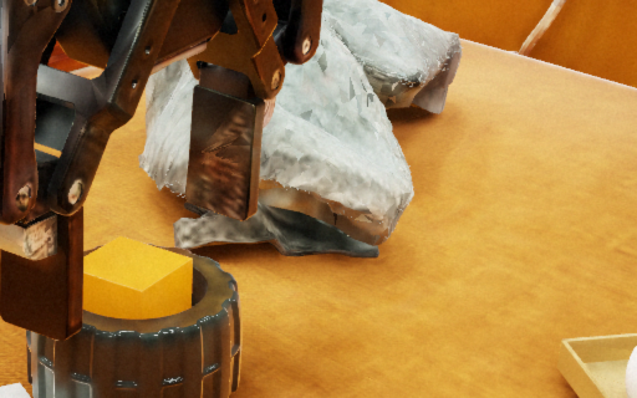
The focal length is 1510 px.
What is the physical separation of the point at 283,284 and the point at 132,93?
15.1 centimetres

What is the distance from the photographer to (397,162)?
1.698 ft

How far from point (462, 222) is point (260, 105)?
0.139m

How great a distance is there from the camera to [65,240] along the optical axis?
0.367 metres

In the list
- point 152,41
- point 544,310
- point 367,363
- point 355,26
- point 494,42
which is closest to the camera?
point 152,41

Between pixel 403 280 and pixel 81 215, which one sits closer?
pixel 81 215

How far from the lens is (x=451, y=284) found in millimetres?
505

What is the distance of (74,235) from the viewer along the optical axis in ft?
1.209

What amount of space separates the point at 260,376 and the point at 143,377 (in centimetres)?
5.2

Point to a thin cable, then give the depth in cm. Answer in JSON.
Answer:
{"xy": [545, 24], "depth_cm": 74.5}

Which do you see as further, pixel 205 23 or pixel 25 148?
pixel 205 23

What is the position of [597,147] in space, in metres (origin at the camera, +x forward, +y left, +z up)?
(0.622, -0.115, 0.021)

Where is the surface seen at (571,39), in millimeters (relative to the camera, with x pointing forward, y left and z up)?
(766, -128, 81)

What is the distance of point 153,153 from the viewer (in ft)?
1.770

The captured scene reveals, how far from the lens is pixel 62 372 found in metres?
0.406

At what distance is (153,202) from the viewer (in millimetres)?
553

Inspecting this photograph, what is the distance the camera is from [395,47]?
1.826 feet

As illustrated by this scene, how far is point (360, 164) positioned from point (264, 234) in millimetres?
43
